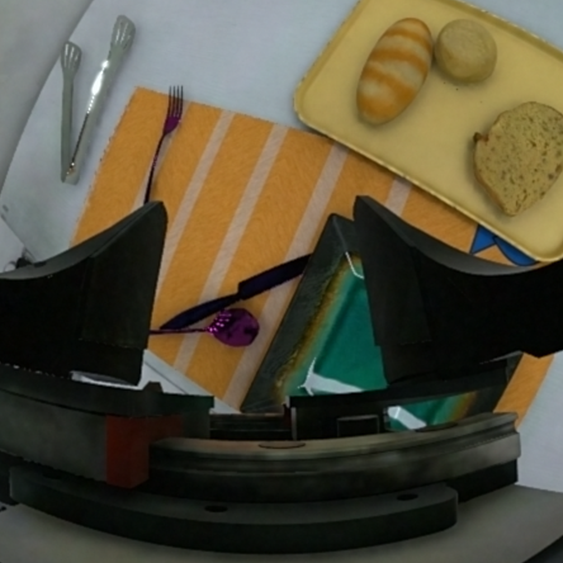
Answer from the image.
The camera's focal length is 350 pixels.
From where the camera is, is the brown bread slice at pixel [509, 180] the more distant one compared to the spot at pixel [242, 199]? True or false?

False.

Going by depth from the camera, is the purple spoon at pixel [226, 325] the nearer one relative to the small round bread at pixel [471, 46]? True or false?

False.

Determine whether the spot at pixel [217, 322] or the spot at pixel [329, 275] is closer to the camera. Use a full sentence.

The spot at pixel [217, 322] and the spot at pixel [329, 275] differ in depth, and the closer of them is the spot at pixel [329, 275].

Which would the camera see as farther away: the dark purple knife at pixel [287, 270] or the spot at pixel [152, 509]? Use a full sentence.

Comparing the spot at pixel [152, 509] and the dark purple knife at pixel [287, 270], the more distant object is the dark purple knife at pixel [287, 270].

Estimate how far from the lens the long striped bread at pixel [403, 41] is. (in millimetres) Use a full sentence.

The camera sees the long striped bread at pixel [403, 41] at a depth of 253 millimetres.

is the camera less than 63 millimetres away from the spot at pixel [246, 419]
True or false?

False.

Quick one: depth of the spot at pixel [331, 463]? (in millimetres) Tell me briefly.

The spot at pixel [331, 463] sits 36 millimetres from the camera.

